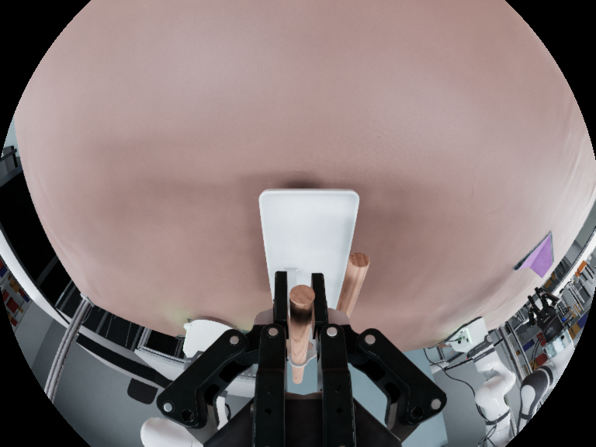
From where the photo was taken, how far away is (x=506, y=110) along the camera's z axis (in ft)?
0.61

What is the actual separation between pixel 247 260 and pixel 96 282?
0.58m

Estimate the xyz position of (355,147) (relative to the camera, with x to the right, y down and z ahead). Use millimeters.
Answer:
(73, -96, 246)

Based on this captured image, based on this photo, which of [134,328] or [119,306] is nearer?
[119,306]

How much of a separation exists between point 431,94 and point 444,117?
0.128 feet

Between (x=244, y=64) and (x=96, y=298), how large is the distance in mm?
899

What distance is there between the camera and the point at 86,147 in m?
0.21

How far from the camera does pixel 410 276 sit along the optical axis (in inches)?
15.56

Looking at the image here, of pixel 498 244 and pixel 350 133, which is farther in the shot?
pixel 498 244

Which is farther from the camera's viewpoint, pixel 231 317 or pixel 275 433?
pixel 231 317

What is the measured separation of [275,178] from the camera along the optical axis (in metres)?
0.27

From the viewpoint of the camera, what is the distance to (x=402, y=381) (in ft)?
0.22

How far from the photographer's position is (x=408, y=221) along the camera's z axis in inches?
12.33

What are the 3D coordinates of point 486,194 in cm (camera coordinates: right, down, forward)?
(35.8, -5.5, 28.1)

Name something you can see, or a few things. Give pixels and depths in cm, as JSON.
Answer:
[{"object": "purple towel", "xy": [530, 261], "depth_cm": 41.1}]

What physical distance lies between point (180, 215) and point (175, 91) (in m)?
0.19

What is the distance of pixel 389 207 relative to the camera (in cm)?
29.8

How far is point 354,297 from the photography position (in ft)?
0.49
